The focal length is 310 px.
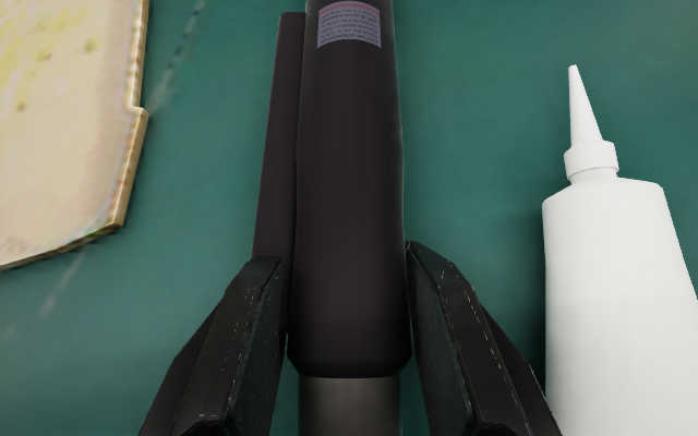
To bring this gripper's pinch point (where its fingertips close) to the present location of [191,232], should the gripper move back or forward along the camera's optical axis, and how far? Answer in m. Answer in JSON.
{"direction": "forward", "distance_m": 0.027}

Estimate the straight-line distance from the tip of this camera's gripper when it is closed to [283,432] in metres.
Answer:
0.062

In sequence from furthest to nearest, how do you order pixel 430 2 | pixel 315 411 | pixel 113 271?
pixel 430 2 → pixel 113 271 → pixel 315 411

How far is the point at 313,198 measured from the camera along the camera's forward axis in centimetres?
8.0

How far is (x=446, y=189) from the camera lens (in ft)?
0.384

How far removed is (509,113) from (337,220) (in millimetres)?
93

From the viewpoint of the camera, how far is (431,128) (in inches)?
4.95

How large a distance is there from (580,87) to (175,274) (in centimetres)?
15.4

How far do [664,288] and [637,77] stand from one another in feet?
0.315

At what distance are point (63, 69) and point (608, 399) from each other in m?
0.239

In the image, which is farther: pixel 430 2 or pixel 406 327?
pixel 430 2

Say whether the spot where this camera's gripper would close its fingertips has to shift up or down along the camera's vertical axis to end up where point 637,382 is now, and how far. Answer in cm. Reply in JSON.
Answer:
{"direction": "down", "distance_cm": 2.9}

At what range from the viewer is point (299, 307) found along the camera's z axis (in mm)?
72

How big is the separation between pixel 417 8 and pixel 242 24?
0.279 feet

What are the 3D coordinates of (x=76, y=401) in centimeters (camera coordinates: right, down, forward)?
(-9.2, 6.2, 10.6)

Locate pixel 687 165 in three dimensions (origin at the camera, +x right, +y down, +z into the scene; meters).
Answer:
(0.120, -0.019, 0.111)

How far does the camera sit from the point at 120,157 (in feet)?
0.424

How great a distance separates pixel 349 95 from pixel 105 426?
13.1 centimetres

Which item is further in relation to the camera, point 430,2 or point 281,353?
point 430,2

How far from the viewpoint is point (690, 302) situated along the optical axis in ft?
0.246

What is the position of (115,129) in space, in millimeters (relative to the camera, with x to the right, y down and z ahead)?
(-101, -38, 134)

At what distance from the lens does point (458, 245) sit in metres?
0.110

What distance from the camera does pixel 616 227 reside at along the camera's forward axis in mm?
79

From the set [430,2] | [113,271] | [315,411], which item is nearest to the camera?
[315,411]

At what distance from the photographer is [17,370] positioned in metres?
0.111

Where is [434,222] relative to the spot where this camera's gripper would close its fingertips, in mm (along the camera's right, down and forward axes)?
(31, -7, 18)
